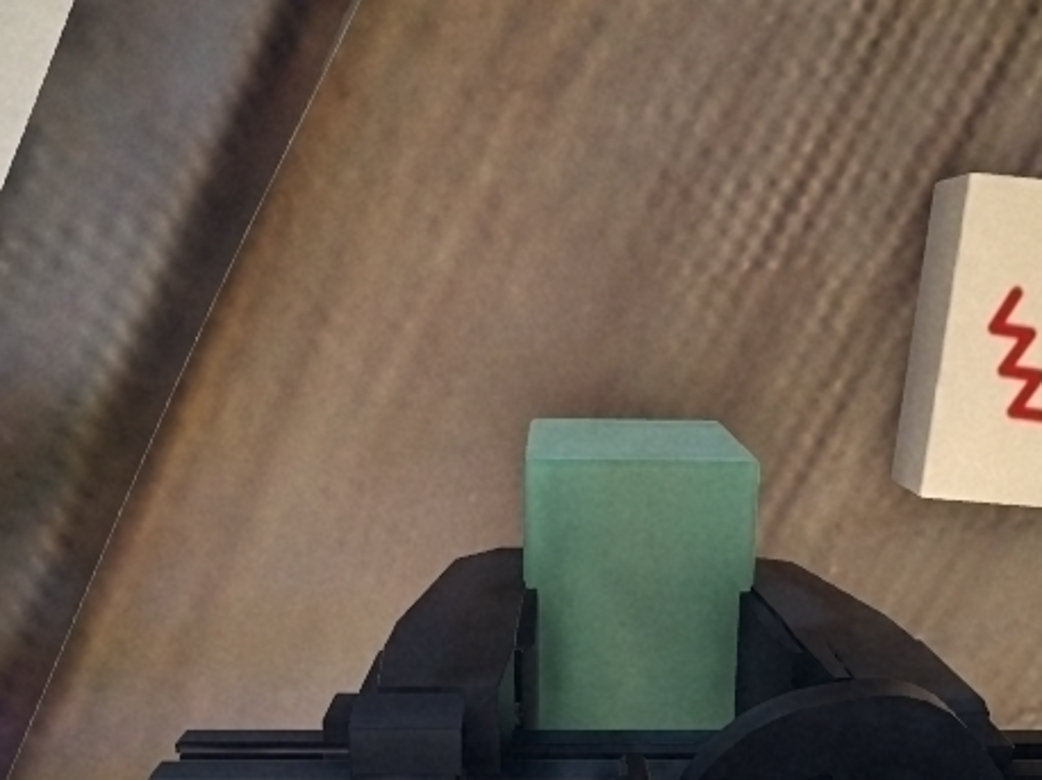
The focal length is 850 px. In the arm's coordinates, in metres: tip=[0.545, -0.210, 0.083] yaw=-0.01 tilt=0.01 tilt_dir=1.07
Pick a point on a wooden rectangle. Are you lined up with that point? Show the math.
Wooden rectangle: at (963, 424)
Spot straight below the gripper: (604, 526)
Error right in the picture ≈ 0.067 m
Error up in the picture ≈ 0.025 m
Picture right, in the arm's axes = (cos(yaw), sin(yaw)) = (cos(-0.01), sin(-0.01)) = (1.000, -0.010)
Picture up, in the arm's axes = (-sin(yaw), cos(yaw)) = (0.010, 1.000)
Move = error right × picture right + error up × picture up = 0.067 × (1.000, -0.010) + 0.025 × (0.010, 1.000) = (0.067, 0.024) m
Goal = tip + move = (0.545, -0.210) + (0.067, 0.024) = (0.612, -0.186) m
Distance to move = √(0.067² + 0.024²) = 0.071 m
Lined up (within 0.02 m)? 0.071 ≥ 0.02, so no
